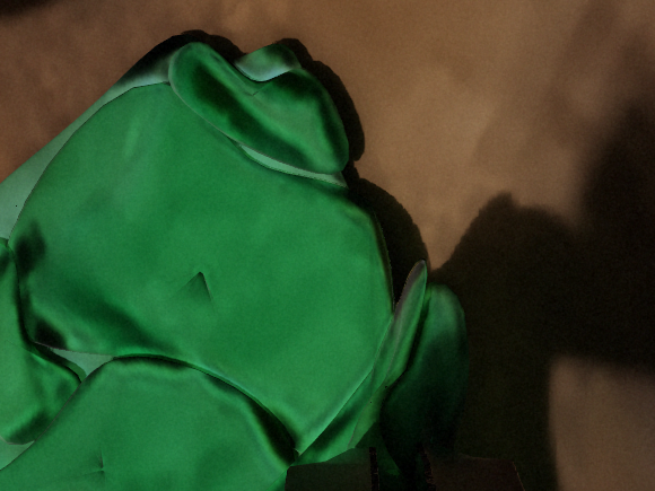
Question: Is the gap between the camera and the point at <317, 341> smaller than 50 cm? (Y/N)
Answer: Y.

Question: Tell me the distance from the viewpoint to the point at <268, 239>. Report lengths in cm.
Answer: 30.6

Question: How far is the point at <317, 341> to the point at <578, 18>? Report lengths in cm.
Answer: 9.1

Question: Tell me how far into the scene the point at <73, 215> sits, measured from the camera. Report lengths in cm.
Answer: 34.7

Question: Assess if the point at <296, 156> is at a larger distance from the camera than the point at <654, 342>. (Y/N)
Answer: Y.

Question: depth of the point at <352, 130>
Report lengths in cm.
Answer: 29.7

Question: Estimate the distance between the camera and the point at <578, 18>. Report lengths in cm.
Answer: 26.0

Question: How far is it from the point at <654, 342> over to the point at <296, 156>? Report lengths in cm.
Answer: 8.8

